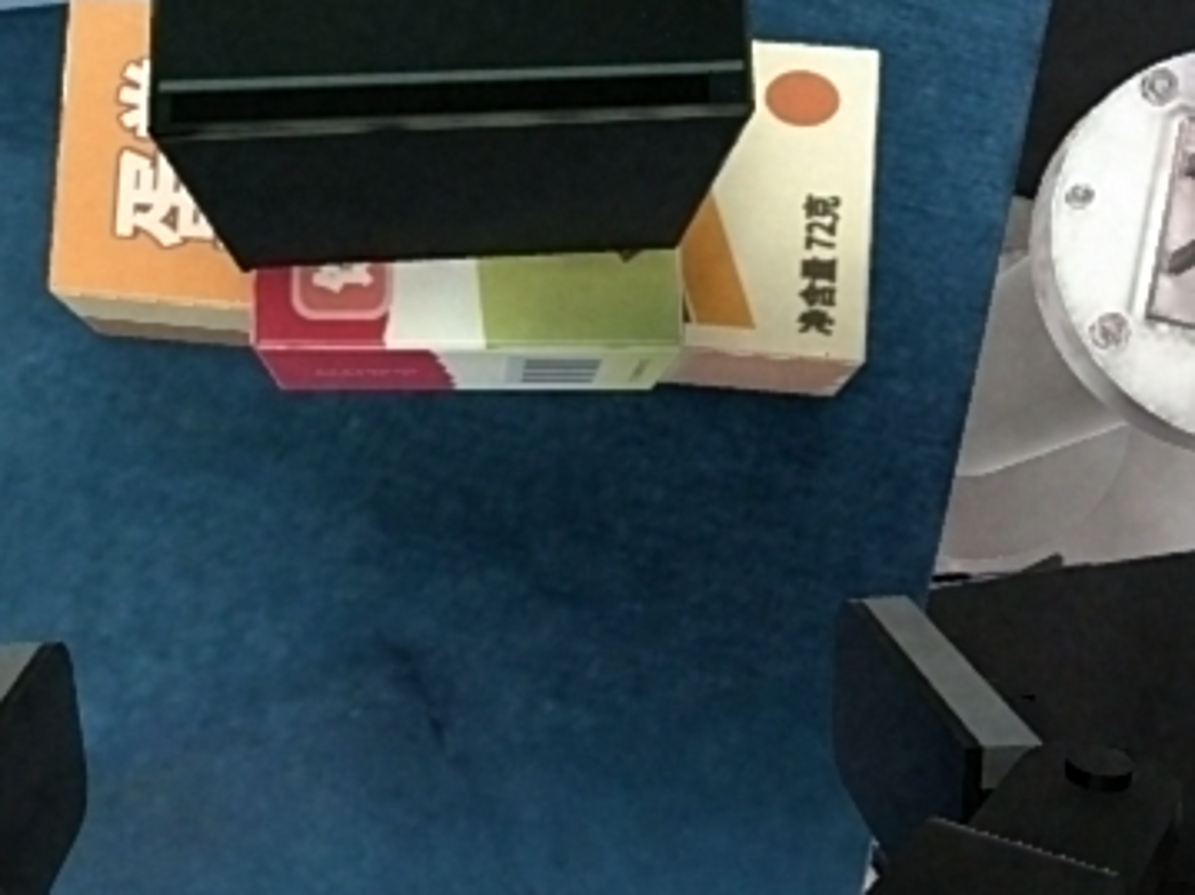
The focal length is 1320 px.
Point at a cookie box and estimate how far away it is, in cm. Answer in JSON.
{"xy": [480, 314], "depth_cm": 30.5}
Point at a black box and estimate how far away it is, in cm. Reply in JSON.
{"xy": [527, 38], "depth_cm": 22.6}
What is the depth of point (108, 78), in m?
0.359
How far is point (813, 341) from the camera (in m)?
0.352
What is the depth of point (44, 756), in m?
0.135
